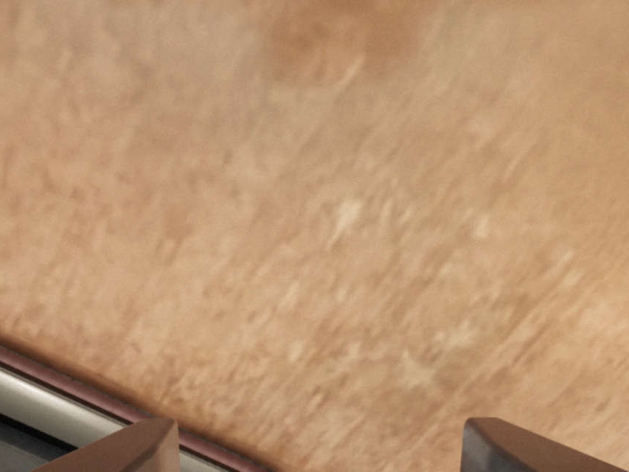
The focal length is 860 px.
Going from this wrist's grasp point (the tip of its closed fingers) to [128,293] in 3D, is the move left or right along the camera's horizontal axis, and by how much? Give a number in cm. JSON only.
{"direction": "left", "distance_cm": 4.6}

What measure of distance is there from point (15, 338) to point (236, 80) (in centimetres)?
9.1

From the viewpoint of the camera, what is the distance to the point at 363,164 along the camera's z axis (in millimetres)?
192

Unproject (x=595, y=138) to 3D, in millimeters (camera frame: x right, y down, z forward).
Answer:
(61, -21, 189)

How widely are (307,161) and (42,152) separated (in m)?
0.06

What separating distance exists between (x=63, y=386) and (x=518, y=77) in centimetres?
13.2

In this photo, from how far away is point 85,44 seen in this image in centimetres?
17.9

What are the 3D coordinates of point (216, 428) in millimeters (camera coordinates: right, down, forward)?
(-27, 52, 233)

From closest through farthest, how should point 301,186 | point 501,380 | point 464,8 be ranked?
point 464,8
point 301,186
point 501,380

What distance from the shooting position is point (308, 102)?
18.5 cm

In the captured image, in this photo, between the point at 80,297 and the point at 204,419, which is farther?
the point at 204,419

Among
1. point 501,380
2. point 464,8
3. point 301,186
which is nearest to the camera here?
point 464,8

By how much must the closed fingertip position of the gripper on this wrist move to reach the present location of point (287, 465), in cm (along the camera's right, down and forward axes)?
(-0.8, 3.8, 13.2)

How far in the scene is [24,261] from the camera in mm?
206

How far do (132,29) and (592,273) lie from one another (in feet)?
0.39

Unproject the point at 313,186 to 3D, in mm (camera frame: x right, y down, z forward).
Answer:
(0, -11, 195)

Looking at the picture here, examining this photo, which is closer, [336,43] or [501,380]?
[336,43]

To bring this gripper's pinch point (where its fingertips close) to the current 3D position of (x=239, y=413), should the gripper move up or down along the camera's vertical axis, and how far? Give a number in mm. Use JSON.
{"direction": "down", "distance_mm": 21}

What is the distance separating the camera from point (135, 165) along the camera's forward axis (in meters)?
0.19

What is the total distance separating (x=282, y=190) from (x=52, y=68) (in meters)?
0.06

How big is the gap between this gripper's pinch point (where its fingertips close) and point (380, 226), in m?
0.10

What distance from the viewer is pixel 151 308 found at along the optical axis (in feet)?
0.70

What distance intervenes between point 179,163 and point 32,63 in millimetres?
37

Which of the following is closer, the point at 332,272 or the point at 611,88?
the point at 611,88

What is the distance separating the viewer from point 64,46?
0.587 feet

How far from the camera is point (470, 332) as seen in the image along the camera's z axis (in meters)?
0.22

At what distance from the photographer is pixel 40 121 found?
187mm
